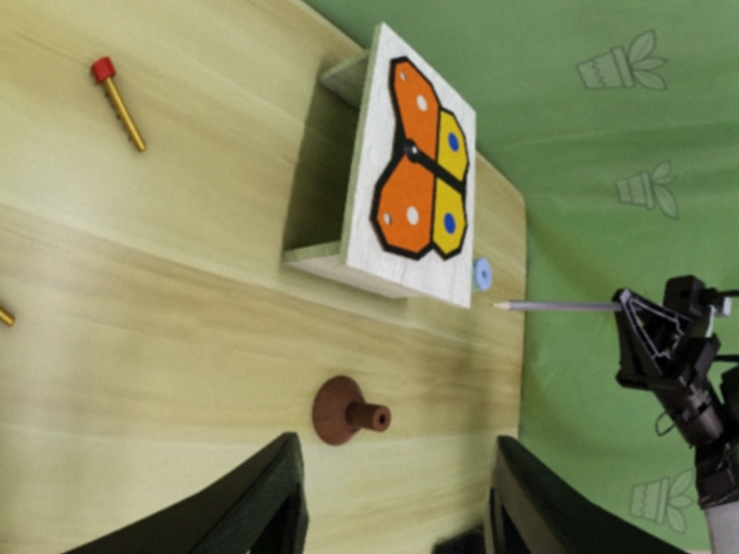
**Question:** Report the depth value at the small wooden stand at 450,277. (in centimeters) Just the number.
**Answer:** 41.8

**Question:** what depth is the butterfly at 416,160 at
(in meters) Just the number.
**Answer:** 0.383

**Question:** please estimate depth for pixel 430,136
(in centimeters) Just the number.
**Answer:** 40.6

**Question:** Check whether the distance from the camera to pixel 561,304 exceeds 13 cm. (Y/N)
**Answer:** Y

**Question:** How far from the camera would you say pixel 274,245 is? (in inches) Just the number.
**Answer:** 15.2

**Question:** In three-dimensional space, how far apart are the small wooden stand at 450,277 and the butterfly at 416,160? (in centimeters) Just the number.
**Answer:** 12.0

